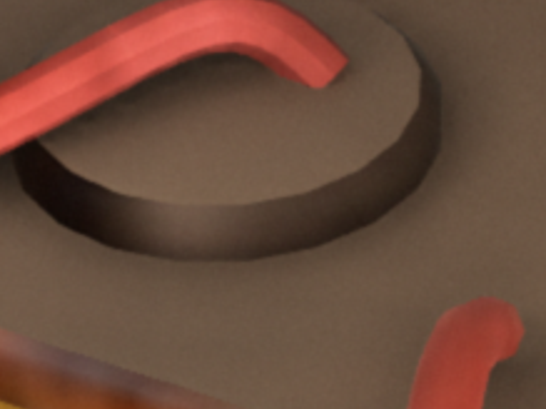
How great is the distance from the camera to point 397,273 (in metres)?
0.450

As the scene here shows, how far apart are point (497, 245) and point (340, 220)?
1.5 cm

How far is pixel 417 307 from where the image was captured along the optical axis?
44.5cm

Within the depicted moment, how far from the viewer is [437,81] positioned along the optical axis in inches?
18.44

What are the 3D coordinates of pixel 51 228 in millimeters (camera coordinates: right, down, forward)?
(-21, 2, 458)

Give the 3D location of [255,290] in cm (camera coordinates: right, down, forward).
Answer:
(-0.2, 0.8, 44.8)

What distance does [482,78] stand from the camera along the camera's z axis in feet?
1.556

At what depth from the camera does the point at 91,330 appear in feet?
1.459

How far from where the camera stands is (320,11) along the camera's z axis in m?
0.476

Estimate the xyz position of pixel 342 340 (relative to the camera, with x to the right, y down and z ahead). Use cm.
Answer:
(0.6, 1.2, 44.2)

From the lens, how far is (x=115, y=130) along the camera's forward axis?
0.461m

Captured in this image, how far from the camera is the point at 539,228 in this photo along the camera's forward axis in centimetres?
45.4

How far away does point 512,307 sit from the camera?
1.415 ft

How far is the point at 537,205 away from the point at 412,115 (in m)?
0.015
